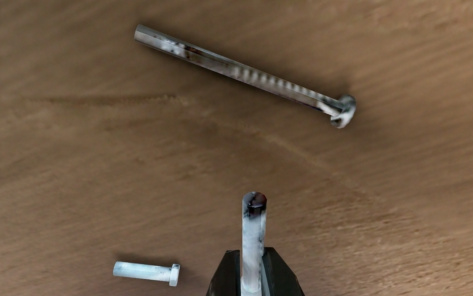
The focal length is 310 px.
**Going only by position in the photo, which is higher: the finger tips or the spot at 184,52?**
the spot at 184,52

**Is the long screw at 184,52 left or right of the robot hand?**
left

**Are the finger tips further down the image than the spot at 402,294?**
no

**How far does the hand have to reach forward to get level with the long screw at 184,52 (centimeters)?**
around 3.2 cm

